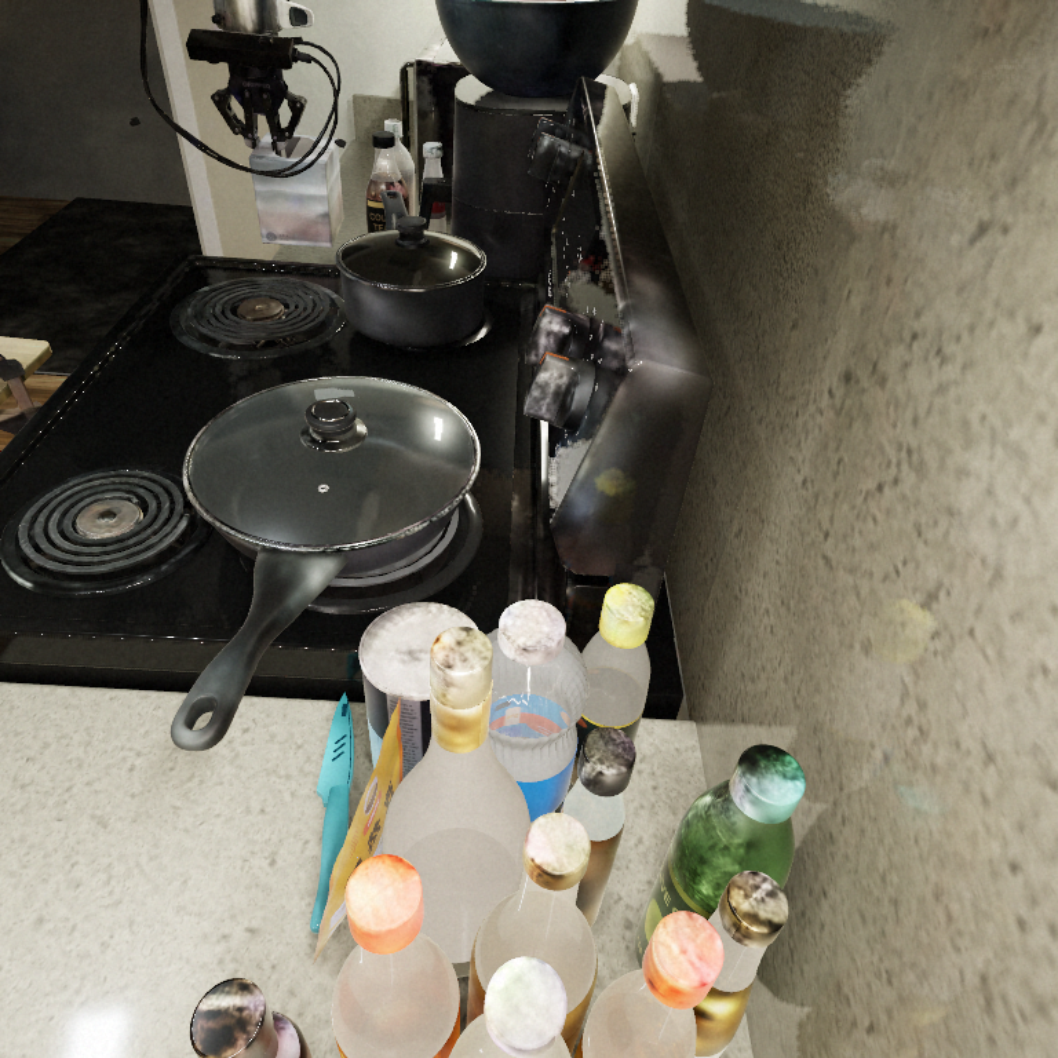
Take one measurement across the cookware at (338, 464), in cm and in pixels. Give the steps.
Real size ≈ 26.2 cm
Edge pixels: (183, 464), (479, 464)
Size in the image = 479 - 183 = 296 px
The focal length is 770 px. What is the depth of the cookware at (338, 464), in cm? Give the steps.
Distance = focal length · real size / size in the image = 770 · 26.2 / 296 = 68.2 cm
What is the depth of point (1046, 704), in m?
0.25
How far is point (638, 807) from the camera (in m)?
0.61
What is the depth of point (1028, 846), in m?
0.25
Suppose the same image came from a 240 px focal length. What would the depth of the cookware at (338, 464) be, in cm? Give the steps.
Distance = focal length · real size / size in the image = 240 · 26.2 / 296 = 21.2 cm
